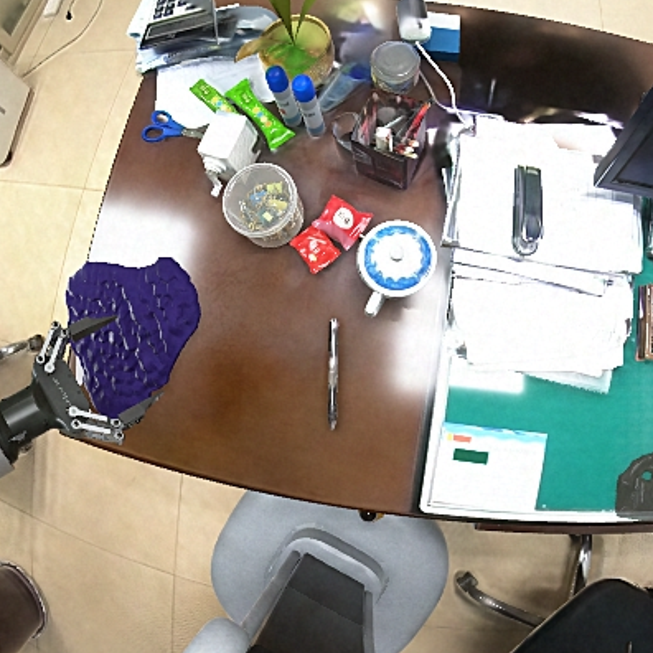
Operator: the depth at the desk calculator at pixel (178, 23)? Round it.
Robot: about 68 cm
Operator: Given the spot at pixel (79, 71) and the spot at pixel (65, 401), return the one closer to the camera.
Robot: the spot at pixel (65, 401)
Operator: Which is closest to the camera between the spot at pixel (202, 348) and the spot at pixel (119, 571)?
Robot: the spot at pixel (202, 348)
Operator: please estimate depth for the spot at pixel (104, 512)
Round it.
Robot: about 147 cm
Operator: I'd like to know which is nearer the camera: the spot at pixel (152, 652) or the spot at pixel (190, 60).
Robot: the spot at pixel (190, 60)
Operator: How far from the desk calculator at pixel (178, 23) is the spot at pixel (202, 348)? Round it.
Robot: about 52 cm
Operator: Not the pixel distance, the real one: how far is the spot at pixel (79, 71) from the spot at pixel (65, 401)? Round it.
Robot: about 183 cm
